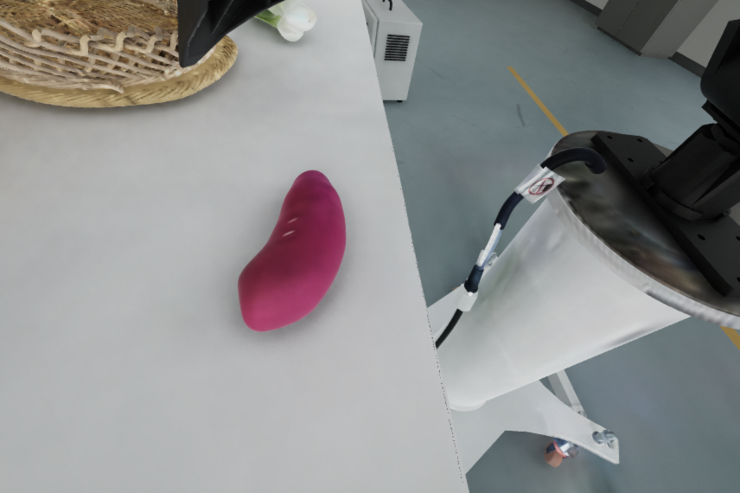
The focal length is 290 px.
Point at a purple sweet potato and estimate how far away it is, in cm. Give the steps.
Location: (297, 248)
Edge pixels: (255, 331), (336, 192)
Apparent size = √((336 − 255)² + (331 − 192)²) = 161 px
Real size ≈ 8.7 cm
Depth = focal length × real size / apparent size = 290 × 8.7 / 161 = 15.7 cm
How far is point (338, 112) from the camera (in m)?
0.298
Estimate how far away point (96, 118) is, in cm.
23.9
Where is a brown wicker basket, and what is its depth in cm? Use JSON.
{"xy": [112, 42], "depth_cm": 21.9}
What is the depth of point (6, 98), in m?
0.238
